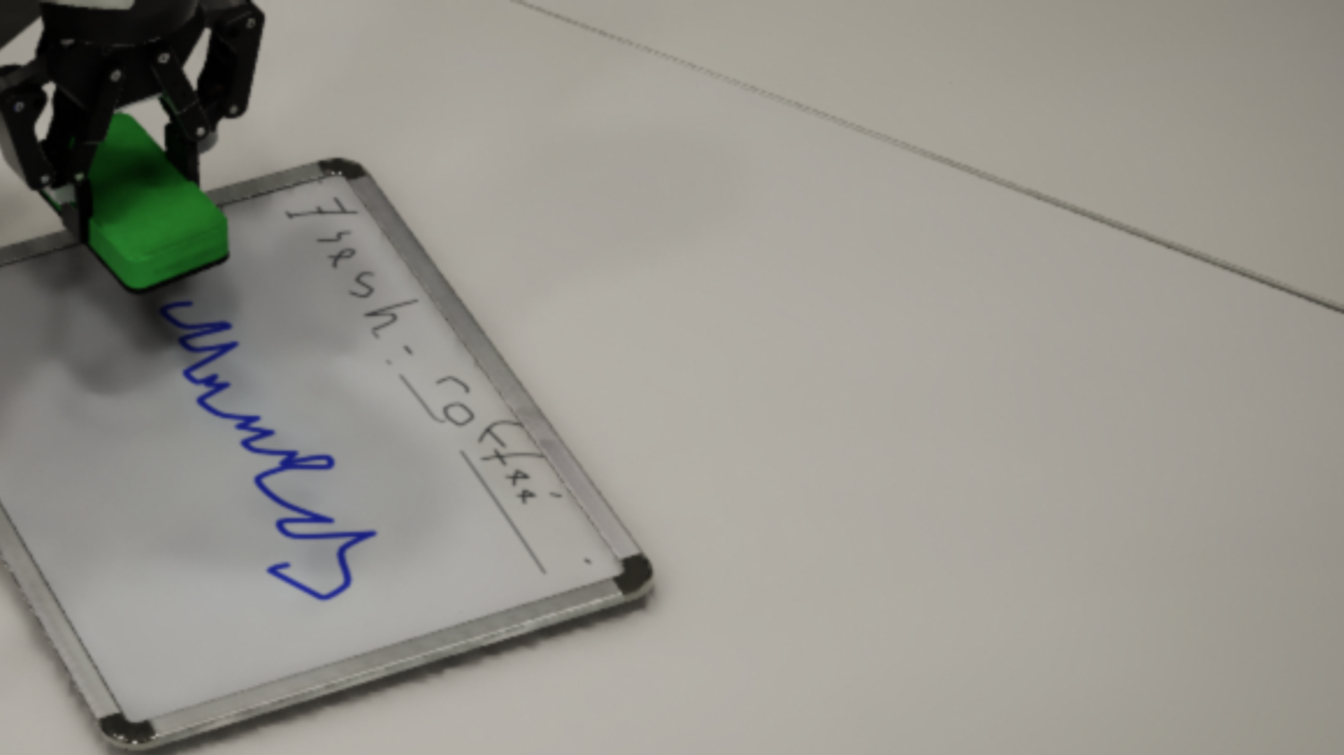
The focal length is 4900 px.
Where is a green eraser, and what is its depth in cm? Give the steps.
Position in the image: (165, 231)
Endpoints: (95, 257), (183, 175)
Size in the image = √((183 - 95)² + (257 - 175)²) = 120 px
True size ≈ 6.1 cm
Depth = focal length · true size / size in the image = 4900 · 6.1 / 120 = 249.1 cm
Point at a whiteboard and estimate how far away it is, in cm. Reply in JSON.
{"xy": [152, 442], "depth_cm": 232.3}
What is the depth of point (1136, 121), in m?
2.527
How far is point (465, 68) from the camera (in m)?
2.560
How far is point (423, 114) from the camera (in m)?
2.530
